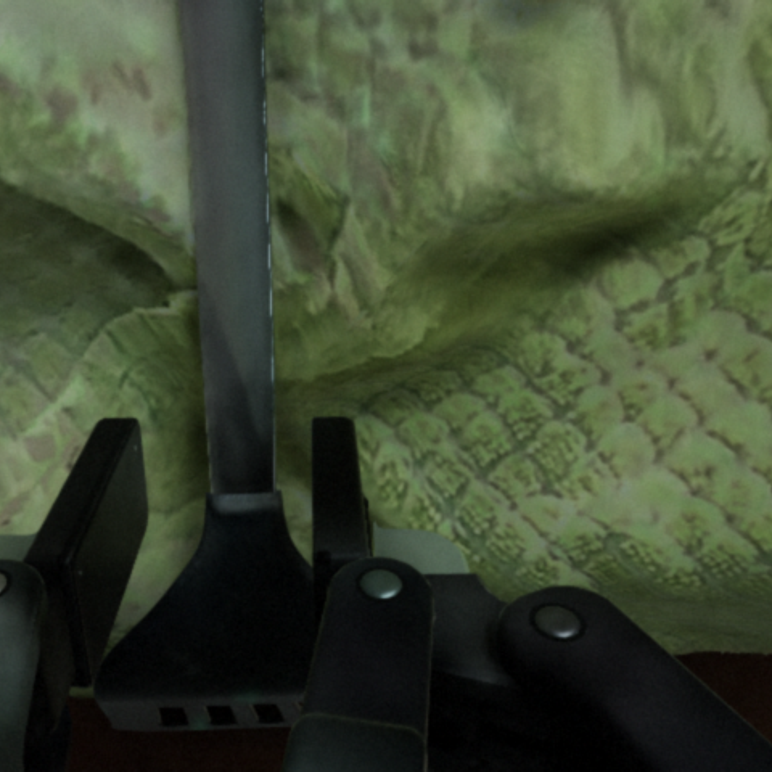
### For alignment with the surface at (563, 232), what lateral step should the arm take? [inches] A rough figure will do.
Right by 2 inches

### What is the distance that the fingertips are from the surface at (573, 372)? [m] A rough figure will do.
~0.07 metres

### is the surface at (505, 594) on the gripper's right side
Yes

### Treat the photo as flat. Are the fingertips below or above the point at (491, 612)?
Above

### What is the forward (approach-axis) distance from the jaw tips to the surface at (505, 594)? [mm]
~22 millimetres

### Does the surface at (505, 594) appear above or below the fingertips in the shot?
Below

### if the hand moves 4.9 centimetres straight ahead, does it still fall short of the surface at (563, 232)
No

